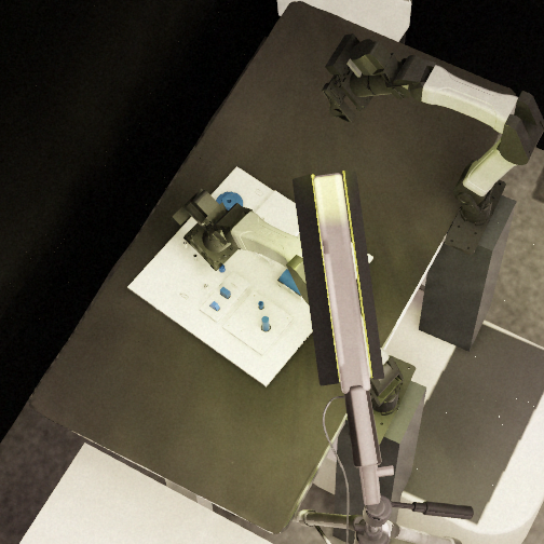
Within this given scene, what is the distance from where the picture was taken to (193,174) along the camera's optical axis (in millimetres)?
3408

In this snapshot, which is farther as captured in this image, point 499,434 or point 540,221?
point 540,221

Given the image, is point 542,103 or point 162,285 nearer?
point 162,285

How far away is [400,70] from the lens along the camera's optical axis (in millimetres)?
3004

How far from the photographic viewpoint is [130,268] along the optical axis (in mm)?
3303

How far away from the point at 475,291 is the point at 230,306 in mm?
625

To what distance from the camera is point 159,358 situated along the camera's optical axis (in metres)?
3.202

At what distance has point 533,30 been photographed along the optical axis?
15.081 ft

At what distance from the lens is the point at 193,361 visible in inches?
125.92

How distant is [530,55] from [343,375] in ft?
7.586

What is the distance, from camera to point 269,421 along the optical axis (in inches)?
123.31

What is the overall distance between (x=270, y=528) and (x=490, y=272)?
845 millimetres

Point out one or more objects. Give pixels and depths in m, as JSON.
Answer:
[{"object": "light stand", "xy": [335, 274], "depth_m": 2.516}]

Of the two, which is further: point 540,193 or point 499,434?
point 540,193

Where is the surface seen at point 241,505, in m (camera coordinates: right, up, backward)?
(-0.063, -0.475, -3.050)

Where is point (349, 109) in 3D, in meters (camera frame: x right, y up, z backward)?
(0.162, 0.341, -3.147)

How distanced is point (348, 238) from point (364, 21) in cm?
159.9

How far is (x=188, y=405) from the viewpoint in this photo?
315.3 cm
